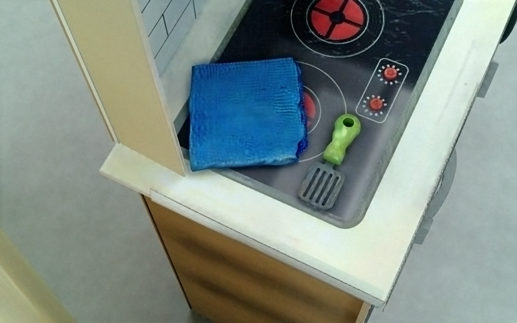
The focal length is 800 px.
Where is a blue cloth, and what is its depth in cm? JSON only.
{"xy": [272, 123], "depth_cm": 73.5}
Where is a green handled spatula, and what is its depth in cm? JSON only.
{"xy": [334, 157], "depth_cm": 71.1}
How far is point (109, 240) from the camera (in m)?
1.421
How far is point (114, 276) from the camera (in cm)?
139.5
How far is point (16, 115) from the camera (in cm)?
152.7
